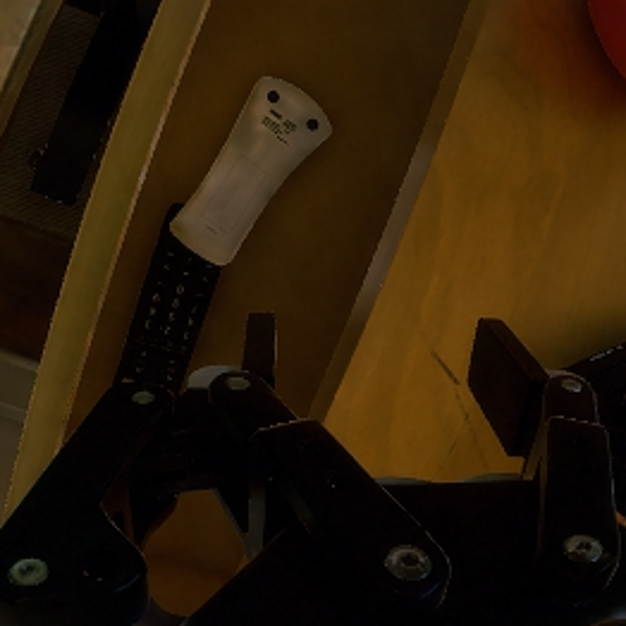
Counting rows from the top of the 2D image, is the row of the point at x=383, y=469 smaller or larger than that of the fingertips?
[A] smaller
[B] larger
B
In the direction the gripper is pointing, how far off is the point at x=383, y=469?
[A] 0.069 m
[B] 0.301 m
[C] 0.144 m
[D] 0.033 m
A
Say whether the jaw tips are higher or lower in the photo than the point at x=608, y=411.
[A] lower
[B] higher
B
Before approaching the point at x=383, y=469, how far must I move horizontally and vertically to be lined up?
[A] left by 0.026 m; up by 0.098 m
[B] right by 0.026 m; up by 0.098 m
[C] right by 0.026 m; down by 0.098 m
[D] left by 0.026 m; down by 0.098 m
C
